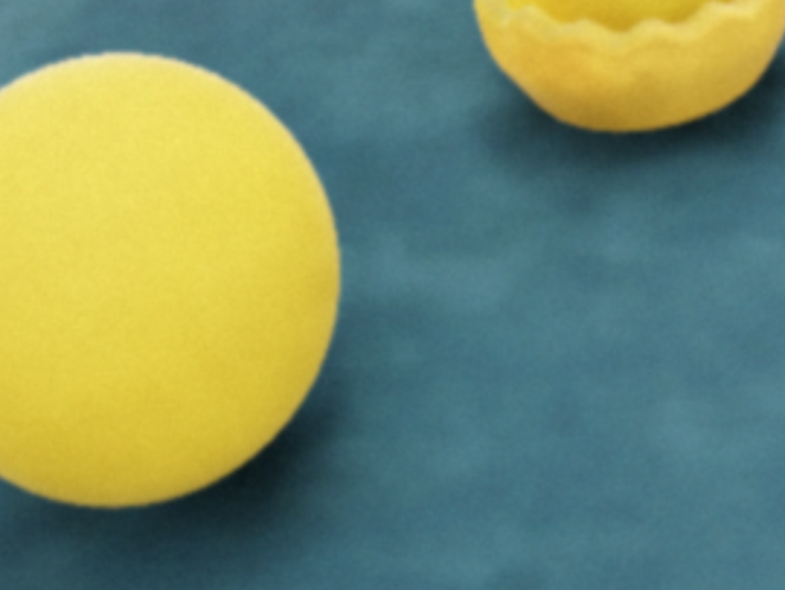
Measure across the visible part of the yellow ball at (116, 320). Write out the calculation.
Real size ≈ 4.8 cm
Endpoints: (116, 55), (116, 505)
Size in pixels = 505 − 55 = 450 px
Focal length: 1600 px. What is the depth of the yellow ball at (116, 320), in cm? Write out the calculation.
Distance from the camera = focal length × real size ÷ size in pixels = 1600 × 4.8 ÷ 450 = 17.1 cm
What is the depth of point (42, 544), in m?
0.188
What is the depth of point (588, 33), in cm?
20.9
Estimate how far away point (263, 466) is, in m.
0.189
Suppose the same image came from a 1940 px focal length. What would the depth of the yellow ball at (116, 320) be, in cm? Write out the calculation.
Distance from the camera = focal length × real size ÷ size in pixels = 1940 × 4.8 ÷ 450 = 20.7 cm
